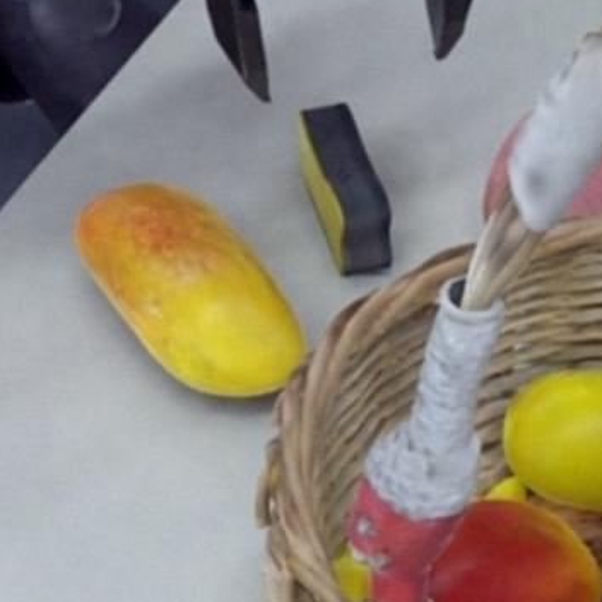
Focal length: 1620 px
Compared with the point at (286, 508), is the point at (156, 426) closer to the camera? Format: JSON Answer: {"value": false}
Compared with the point at (496, 387), is the point at (135, 153) closer to the camera? Format: JSON Answer: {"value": false}
Compared with the point at (65, 17), is the point at (281, 219) closer to the camera? Format: JSON Answer: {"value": true}
what depth is the point at (479, 197) at
In centimeters, please. Format: JSON Answer: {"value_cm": 64.9}
Compute the norm of the vector from the point at (496, 387) to the point at (479, 197). In centimeters, please. Format: JSON Answer: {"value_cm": 13.8}
Can you estimate how far the point at (135, 153) is from the point at (65, 17), in centimeters? Format: JSON Answer: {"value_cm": 27.7}
